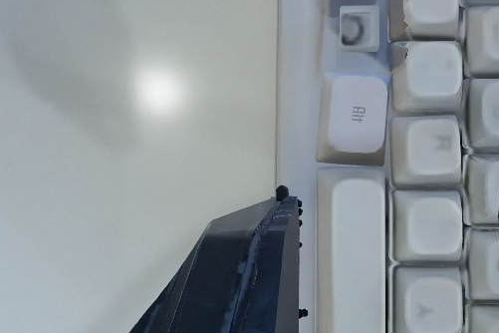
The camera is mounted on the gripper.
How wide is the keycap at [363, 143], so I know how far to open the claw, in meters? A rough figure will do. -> 0.02 meters
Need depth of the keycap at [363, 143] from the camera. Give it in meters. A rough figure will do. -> 0.14 meters
